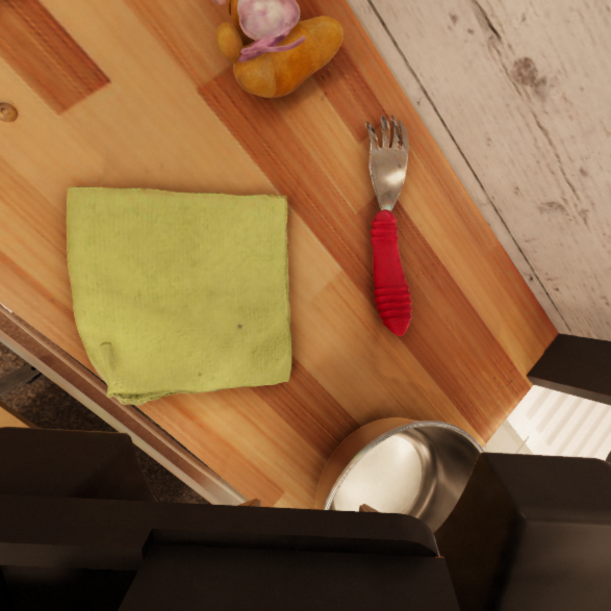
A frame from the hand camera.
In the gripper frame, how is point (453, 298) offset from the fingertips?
0.095m to the right / 0.050m up / 0.130m forward
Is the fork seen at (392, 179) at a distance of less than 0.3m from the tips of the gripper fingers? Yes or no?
yes
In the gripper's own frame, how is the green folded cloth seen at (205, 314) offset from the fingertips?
0.057m to the left / 0.063m up / 0.062m forward
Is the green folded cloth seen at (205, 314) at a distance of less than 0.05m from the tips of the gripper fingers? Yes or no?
no
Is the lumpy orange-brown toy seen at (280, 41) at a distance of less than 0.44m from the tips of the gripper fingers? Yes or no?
yes
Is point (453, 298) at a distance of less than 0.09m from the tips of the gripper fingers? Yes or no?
no
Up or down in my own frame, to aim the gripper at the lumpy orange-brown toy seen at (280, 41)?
up
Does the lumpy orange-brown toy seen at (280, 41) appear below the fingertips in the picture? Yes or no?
no
